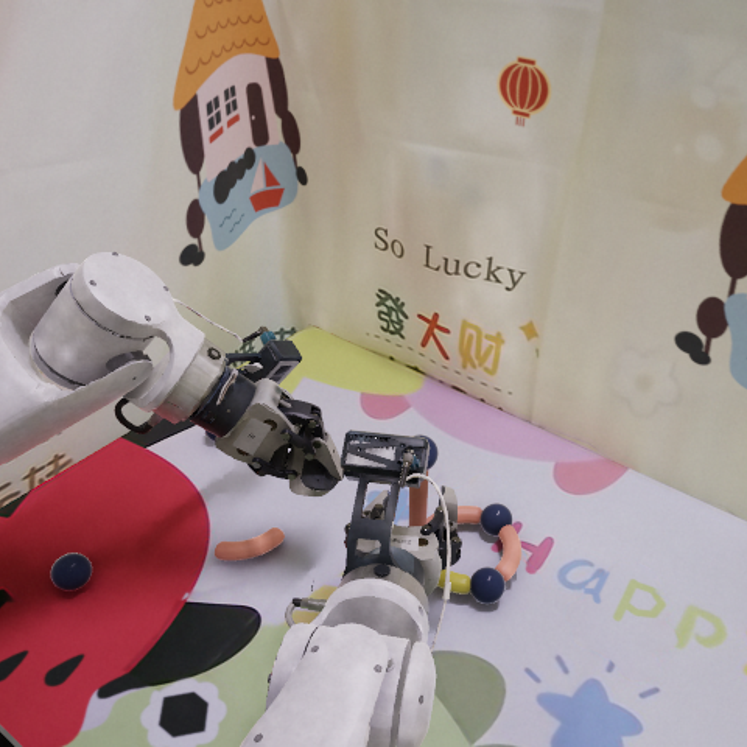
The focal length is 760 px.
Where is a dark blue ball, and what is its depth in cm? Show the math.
Location: (75, 578)
Edges: (71, 552), (71, 590)
Span in pixels = 590 - 552 = 38 px
Real span ~ 3.5 cm
Depth = focal length * real span / span in pixels = 760 * 3.5 / 38 = 70.0 cm
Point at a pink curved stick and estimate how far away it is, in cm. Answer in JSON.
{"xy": [257, 545], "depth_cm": 78.0}
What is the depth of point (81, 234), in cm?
82.4
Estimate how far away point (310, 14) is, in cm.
93.9
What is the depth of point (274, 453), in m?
0.706
